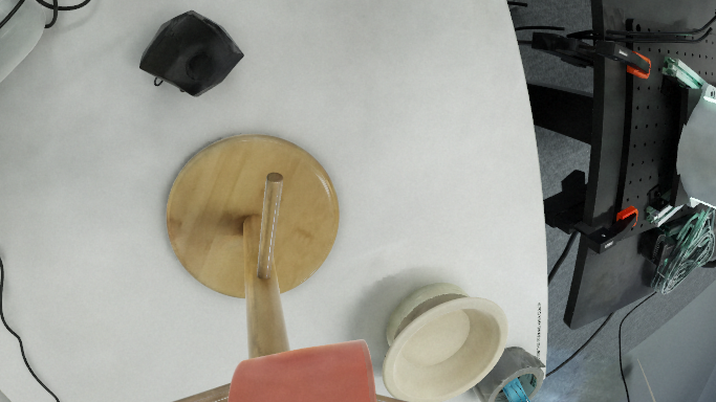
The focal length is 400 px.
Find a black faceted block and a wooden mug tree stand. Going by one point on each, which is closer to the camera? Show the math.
Black faceted block: pixel (194, 41), depth: about 25.4 cm
Wooden mug tree stand: pixel (270, 196), depth: about 20.3 cm
Compare the depths: 20.3 < 25.4
Answer: wooden mug tree stand
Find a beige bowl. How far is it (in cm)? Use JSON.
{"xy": [461, 336], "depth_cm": 46.4}
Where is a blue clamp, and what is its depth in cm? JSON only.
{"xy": [517, 393], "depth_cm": 49.8}
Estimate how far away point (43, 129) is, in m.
0.297
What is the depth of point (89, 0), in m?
0.252
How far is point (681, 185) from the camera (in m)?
0.401
